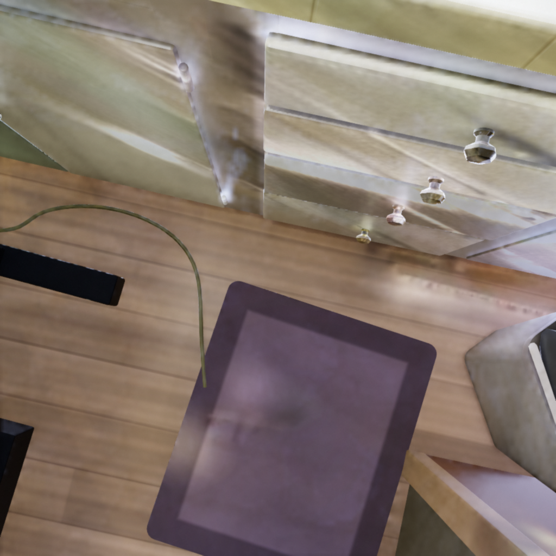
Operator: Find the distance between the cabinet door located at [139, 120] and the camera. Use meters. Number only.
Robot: 0.680
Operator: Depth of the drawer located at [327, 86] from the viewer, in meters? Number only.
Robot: 0.458
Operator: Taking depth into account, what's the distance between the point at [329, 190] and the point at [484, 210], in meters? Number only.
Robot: 0.225
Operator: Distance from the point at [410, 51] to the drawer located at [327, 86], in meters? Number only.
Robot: 0.081
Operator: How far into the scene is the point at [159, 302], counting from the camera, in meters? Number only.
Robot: 1.223
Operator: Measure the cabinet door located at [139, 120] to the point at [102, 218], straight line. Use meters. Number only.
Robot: 0.607
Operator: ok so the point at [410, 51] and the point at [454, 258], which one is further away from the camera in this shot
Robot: point at [454, 258]
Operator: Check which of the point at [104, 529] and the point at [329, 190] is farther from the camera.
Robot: point at [104, 529]
